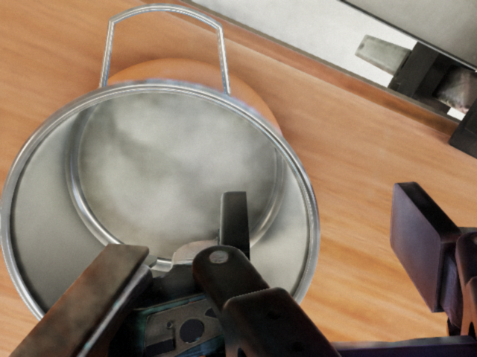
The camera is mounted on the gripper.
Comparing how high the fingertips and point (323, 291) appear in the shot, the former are higher.
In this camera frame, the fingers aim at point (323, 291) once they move down.
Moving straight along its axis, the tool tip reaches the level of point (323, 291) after 6.0 centimeters.
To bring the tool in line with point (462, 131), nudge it right.
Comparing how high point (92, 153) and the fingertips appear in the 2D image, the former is higher.
